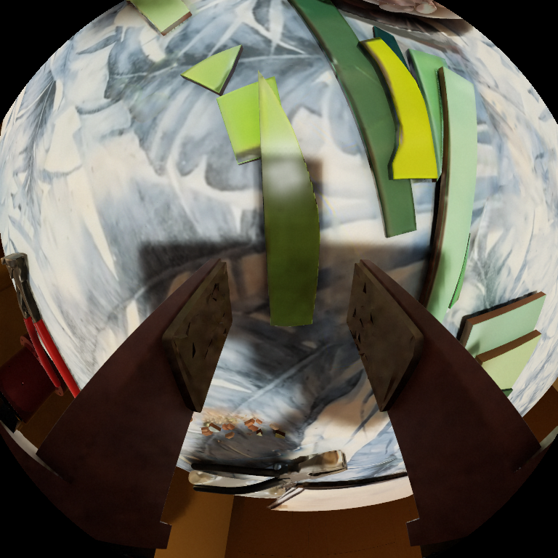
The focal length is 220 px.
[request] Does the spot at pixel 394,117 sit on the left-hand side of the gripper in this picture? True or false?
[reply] false
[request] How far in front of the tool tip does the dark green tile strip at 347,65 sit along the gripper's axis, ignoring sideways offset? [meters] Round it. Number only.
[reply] 0.03
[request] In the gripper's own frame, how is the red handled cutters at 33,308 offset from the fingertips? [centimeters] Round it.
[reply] 24 to the left, then 4 down, then 2 forward
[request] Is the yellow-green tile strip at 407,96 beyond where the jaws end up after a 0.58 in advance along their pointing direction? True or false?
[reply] true
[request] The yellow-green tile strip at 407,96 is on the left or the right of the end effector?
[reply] right
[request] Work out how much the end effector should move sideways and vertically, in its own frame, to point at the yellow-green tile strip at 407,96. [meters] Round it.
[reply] 0.05 to the right, then 0.08 up
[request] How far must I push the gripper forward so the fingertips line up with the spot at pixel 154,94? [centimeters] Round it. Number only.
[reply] 4
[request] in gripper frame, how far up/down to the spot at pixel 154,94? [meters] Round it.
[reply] 0.09 up
